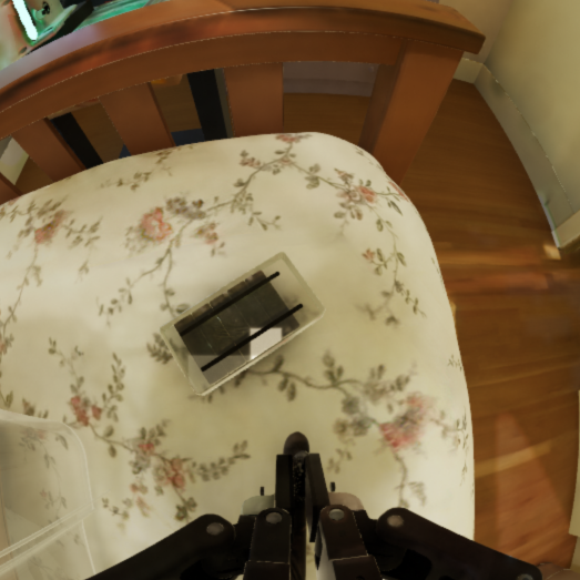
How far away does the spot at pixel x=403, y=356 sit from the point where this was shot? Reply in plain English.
Along the camera's viewing axis, the spot at pixel x=403, y=356 is 0.20m out.

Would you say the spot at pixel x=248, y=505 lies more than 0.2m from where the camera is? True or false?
False.

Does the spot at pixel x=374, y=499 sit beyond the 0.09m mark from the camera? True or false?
True.

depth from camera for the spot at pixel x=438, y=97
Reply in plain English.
In camera coordinates, the spot at pixel x=438, y=97 has a depth of 0.23m.

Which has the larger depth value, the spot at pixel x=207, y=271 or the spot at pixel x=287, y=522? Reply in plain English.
Checking the spot at pixel x=207, y=271 against the spot at pixel x=287, y=522, the farther from the camera turns out to be the spot at pixel x=207, y=271.

